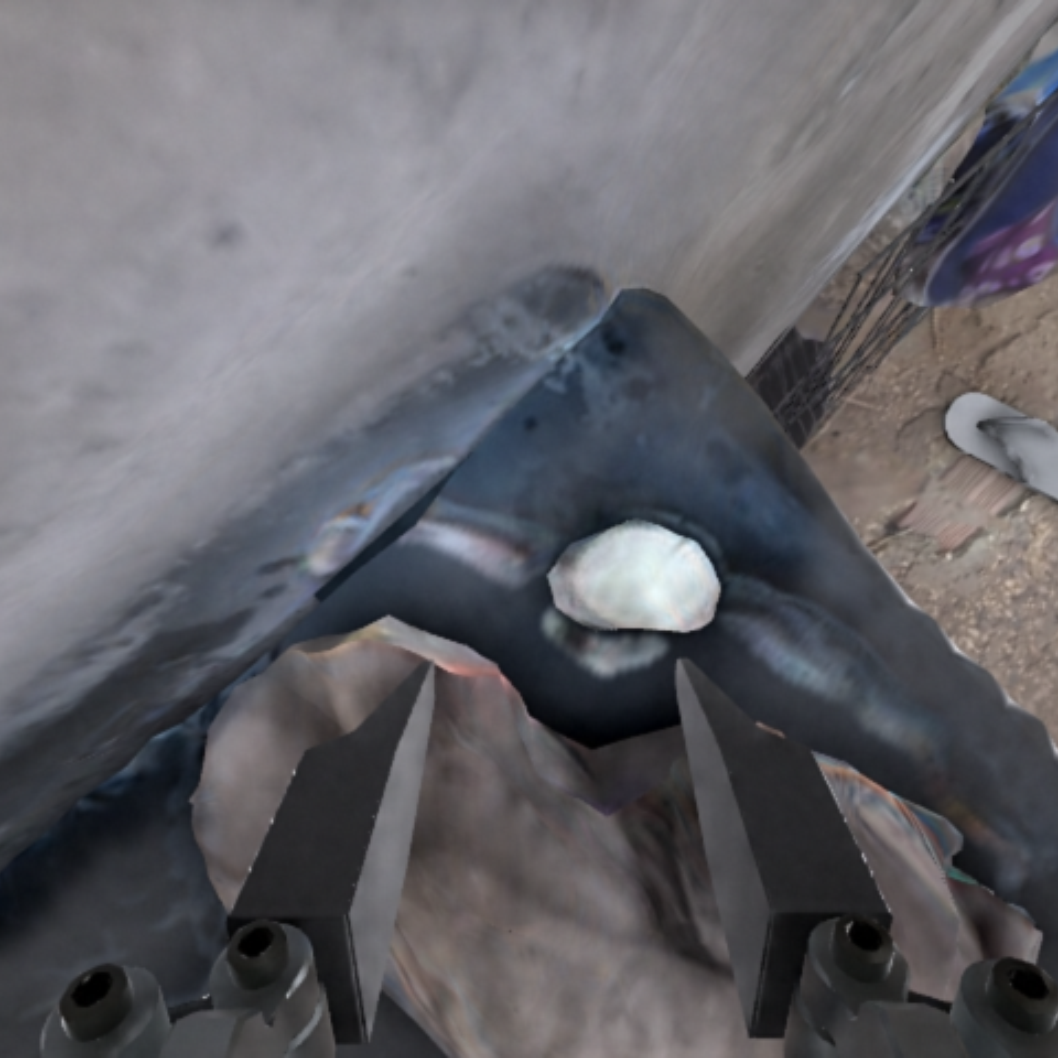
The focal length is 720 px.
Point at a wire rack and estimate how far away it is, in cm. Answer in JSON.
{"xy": [946, 192], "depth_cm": 49.5}
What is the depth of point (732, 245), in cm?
22.5
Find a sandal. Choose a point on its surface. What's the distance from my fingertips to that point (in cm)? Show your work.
Where the fingertips would meet: pixel (556, 669), depth: about 13.4 cm
Sandal: pixel (973, 428), depth: about 106.1 cm
Forward = object depth - fingertip depth = 106.1 - 13.4 = 92.7 cm
Right of the fingertips: about 61.8 cm
Down from the fingertips: about -17.3 cm
Distance = sqrt(forward^2 + right^2 + down^2) = sqrt(92.7^2 + 61.8^2 + (-17.3)^2) = 112.7 cm
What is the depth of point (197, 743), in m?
0.153
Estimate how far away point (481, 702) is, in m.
0.132
